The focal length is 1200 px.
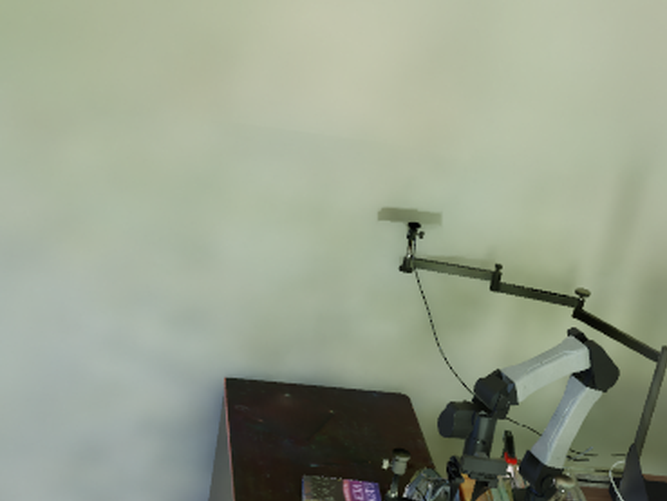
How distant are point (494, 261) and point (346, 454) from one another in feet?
2.166

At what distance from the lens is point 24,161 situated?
9.318 feet

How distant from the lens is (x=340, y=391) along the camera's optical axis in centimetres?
308.9

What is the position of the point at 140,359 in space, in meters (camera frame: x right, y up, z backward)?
(-0.484, -0.275, -3.055)

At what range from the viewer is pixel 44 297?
2.965 meters

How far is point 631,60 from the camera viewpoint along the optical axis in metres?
2.930

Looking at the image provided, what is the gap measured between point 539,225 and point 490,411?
30.99 inches

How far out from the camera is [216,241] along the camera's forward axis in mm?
2967

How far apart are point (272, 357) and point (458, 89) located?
82.7cm

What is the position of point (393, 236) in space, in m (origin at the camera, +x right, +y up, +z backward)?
(0.153, 0.035, -3.019)

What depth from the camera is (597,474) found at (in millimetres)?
2830

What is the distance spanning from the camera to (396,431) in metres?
2.935

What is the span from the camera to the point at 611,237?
3096 mm

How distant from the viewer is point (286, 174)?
115.25 inches

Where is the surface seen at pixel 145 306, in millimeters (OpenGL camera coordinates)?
(-461, -141, -3005)
